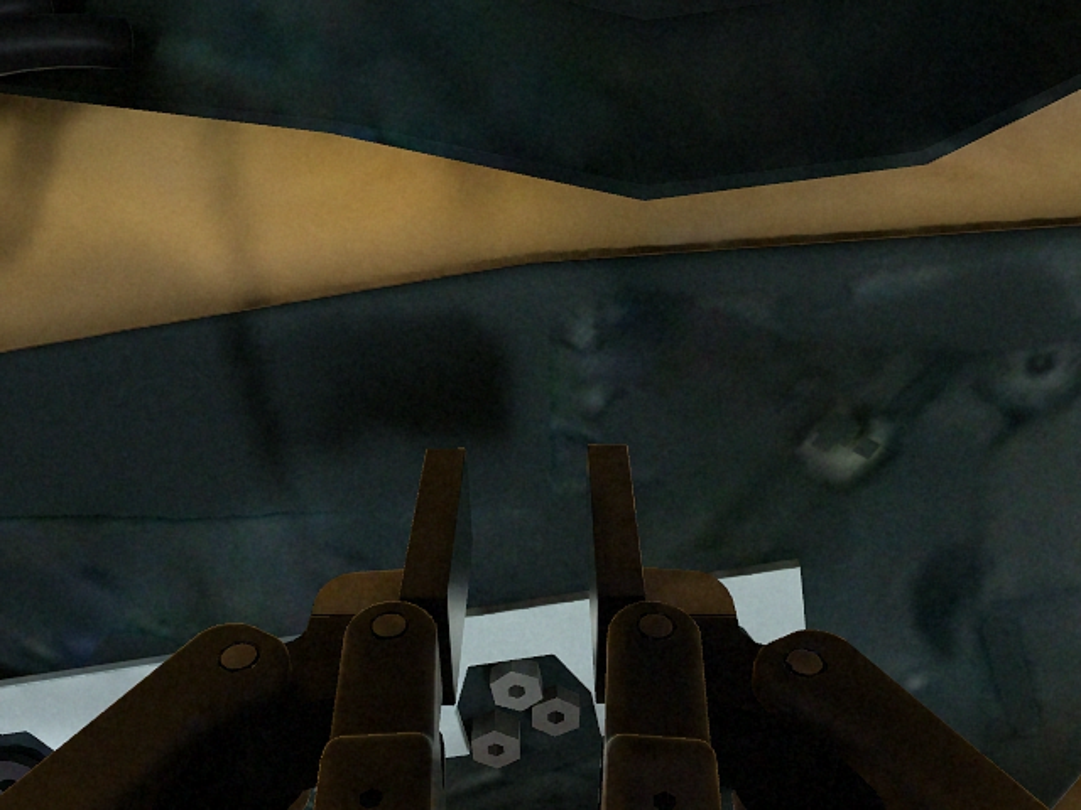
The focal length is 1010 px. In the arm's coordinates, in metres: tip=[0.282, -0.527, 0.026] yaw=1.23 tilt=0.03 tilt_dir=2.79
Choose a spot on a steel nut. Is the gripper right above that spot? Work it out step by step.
Steel nut: pixel (512, 692)
Going straight down, the gripper lands at: (530, 343)
Error right in the image ~ -0.006 m
Error up in the image ~ -0.103 m
Image right, in the arm's axes = (cos(yaw), sin(yaw)) = (cos(1.23), sin(1.23)) = (0.334, 0.942)
Image up, in the arm's axes = (-sin(yaw), cos(yaw)) = (-0.942, 0.334)
Move = error right * image right + error up * image up = -0.006 * (0.334, 0.942) + (-0.103) * (-0.942, 0.334) = (0.095, -0.040) m
Target = tip + move = (0.282, -0.527) + (0.095, -0.040) = (0.377, -0.567) m
Length of the move = sqrt(0.095**2 + (-0.040)**2) = 0.103 m
Lined up (within 0.02 m)? 0.103 >= 0.02, so no
